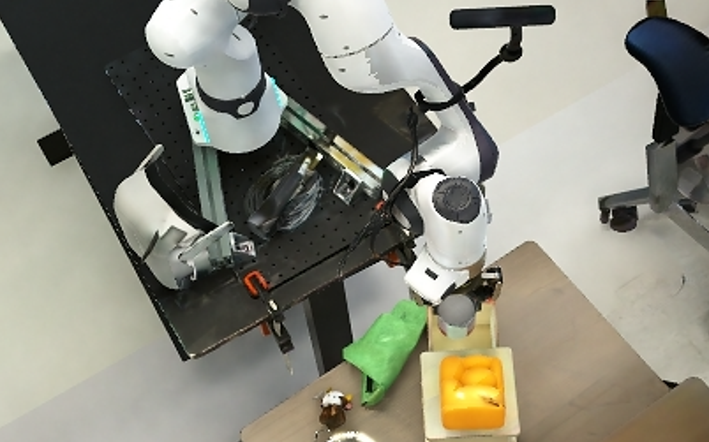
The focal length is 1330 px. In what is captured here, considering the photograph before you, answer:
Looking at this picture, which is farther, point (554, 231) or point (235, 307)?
point (554, 231)

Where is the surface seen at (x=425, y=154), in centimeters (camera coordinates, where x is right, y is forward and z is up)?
(10.3, 192.2, 9.7)

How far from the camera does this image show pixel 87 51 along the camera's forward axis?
2590 millimetres

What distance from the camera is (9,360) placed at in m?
3.138

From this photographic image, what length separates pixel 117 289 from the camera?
10.540ft

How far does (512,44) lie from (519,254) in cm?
37.6

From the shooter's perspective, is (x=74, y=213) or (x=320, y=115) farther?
(x=74, y=213)

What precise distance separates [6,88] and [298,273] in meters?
1.583

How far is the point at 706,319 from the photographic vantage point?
3046 millimetres

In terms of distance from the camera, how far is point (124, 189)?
88.12 inches

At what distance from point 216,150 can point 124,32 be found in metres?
0.371

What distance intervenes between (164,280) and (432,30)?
1507mm

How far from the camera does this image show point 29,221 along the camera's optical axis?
333.6 cm

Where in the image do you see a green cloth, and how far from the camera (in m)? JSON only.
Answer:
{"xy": [394, 337], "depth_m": 2.284}

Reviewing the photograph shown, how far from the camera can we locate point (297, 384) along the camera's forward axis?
3.045 m

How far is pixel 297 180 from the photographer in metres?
2.329

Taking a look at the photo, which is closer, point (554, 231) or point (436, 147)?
point (436, 147)

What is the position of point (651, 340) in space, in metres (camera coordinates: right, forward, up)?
(0.674, 3.030, -0.272)
